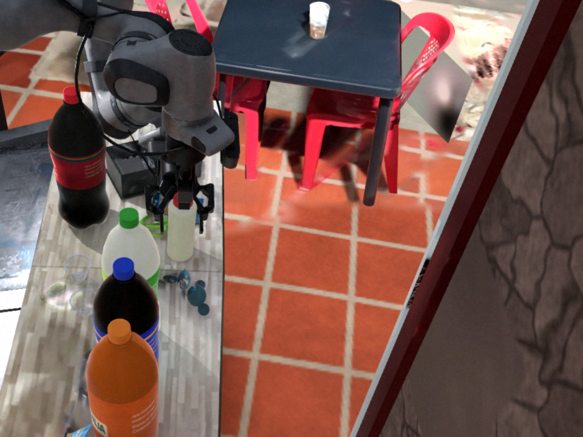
Estimate the camera's range to the orange soda bottle @ (126, 364). Use meters. Reply in plain English. The z-distance from the camera to the orange soda bottle @ (126, 364) is 0.95 m.
Quick one: depth of the clear plastic cup @ (84, 296)? Use meters. Reply in plain English. The clear plastic cup @ (84, 296) is at a depth of 1.33 m.
How far are the dark cola bottle @ (70, 129) and the cream squeeze bottle @ (180, 239) from each other? Use meters. Reply in plain English. Measured point to point, the dark cola bottle @ (70, 129) and the cream squeeze bottle @ (180, 239) are 0.30 m apart.
Is the dark cola bottle @ (70, 129) more in the foreground than the spot at pixel (155, 55)? No.
What's the range from the camera to the cream squeeze bottle @ (180, 239)? Use meters. Reply in plain English. Seen from the camera, the cream squeeze bottle @ (180, 239) lies at a depth of 1.40 m.
What's the range from the camera to the spot at pixel (10, 153)? Use meters. Reply in plain English. The spot at pixel (10, 153) lies at roughly 1.80 m from the camera.
